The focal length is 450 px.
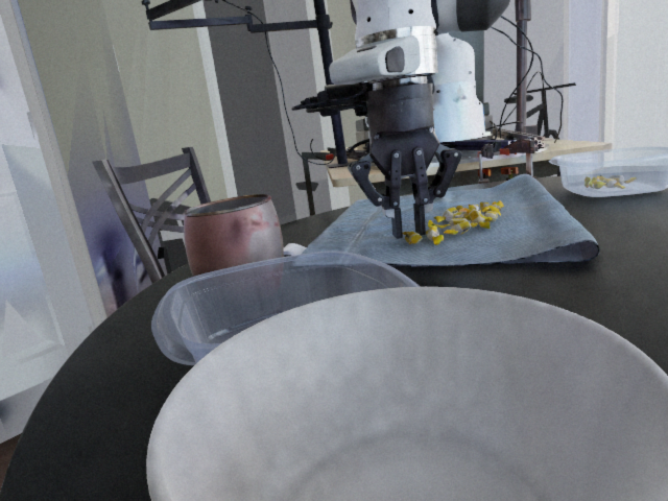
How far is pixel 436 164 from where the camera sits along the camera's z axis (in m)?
1.08

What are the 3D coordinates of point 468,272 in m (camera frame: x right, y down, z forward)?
(0.134, 0.022, 0.453)

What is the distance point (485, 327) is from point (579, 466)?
2.52 inches

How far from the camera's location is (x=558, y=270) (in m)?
0.43

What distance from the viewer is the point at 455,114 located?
1.13 metres

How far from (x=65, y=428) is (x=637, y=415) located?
11.84 inches

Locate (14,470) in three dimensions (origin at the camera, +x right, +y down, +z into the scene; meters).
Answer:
(-0.175, 0.120, 0.248)

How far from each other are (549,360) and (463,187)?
2.601ft

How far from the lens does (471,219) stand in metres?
0.60

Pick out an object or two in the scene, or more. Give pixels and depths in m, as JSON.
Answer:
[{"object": "chair", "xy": [116, 192], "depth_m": 1.183}, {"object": "clear plastic bowl", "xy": [591, 170], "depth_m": 0.680}]

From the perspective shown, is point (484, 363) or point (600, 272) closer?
point (484, 363)

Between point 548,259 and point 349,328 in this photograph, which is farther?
point 548,259

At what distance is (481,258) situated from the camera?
47.8 centimetres

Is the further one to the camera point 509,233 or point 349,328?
point 509,233

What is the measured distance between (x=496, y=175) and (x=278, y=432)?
1.10m

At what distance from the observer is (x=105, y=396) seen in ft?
1.02

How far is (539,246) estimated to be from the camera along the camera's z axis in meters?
0.47

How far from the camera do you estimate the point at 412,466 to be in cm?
20.4
